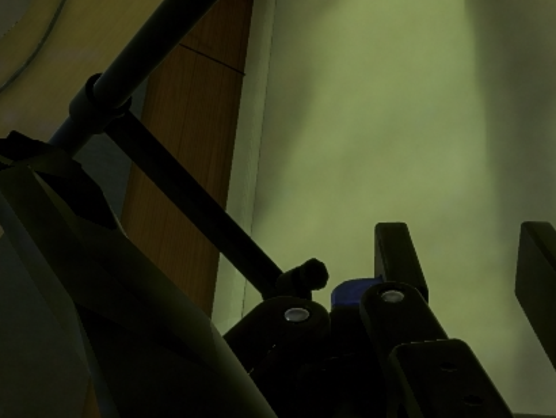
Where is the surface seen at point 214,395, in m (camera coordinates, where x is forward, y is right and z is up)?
(0.019, -0.002, -0.005)

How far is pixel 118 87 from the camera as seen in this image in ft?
1.812

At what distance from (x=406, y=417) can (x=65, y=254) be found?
81 mm

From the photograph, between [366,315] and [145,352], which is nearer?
[145,352]

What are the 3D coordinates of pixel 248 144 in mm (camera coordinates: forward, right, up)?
(2011, -86, 197)

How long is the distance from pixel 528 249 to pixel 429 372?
76 mm

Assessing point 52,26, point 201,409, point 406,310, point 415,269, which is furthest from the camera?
point 52,26

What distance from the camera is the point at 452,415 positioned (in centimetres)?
8.4

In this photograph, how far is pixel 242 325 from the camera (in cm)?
11.5

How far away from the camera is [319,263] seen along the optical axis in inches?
23.67

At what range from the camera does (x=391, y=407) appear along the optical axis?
4.07 inches

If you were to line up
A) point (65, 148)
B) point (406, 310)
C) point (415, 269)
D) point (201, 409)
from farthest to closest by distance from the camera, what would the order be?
point (65, 148) → point (415, 269) → point (406, 310) → point (201, 409)

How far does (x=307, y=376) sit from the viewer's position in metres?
0.116

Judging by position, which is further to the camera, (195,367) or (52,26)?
(52,26)

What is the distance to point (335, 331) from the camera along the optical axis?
0.122 metres

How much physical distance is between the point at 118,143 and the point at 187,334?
601 mm

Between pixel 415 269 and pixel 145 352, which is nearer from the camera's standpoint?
pixel 145 352

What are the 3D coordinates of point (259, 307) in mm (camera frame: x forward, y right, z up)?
(121, -3, -17)

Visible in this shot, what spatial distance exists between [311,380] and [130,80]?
0.463 meters

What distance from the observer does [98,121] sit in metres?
0.587

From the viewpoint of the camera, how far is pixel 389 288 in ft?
0.425
